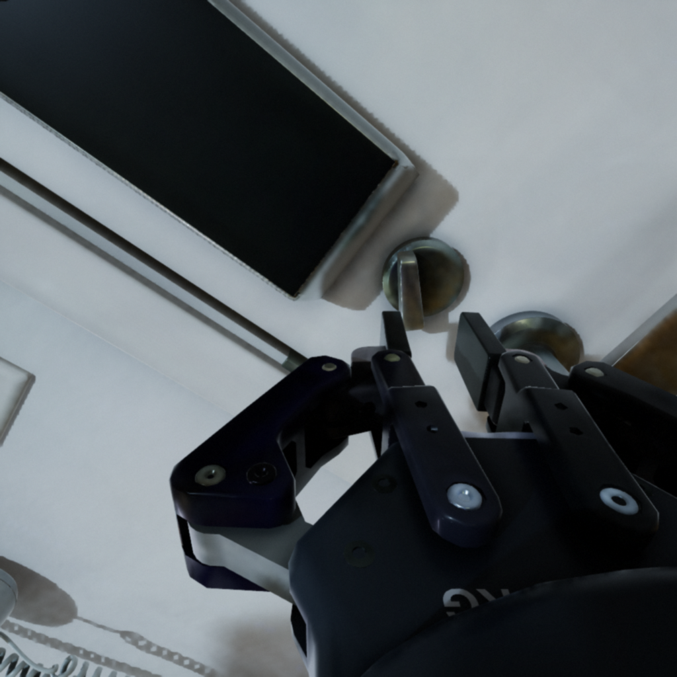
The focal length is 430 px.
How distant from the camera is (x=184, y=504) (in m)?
0.079

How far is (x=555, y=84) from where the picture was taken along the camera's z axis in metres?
0.167

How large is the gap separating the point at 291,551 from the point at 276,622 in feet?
1.000

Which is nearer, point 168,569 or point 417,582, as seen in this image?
point 417,582

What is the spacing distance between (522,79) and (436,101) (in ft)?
0.110

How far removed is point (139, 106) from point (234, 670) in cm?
41.0

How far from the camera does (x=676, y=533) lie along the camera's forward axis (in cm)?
7.5

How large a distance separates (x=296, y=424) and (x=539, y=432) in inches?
2.13

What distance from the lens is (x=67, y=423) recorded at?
9.46 inches

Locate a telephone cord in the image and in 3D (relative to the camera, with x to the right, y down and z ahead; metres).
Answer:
[22,665], at (-0.229, 0.237, 0.311)

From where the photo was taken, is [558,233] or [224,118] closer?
[224,118]

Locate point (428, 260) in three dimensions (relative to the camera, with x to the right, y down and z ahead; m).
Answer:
(0.040, -0.035, 0.192)

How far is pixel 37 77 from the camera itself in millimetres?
137

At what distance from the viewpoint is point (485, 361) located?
0.135 meters

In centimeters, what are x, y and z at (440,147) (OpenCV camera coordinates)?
(4.2, -7.9, 17.8)

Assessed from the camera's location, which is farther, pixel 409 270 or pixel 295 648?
pixel 295 648

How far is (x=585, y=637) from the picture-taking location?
3.6cm

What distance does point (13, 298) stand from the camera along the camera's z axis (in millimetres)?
207
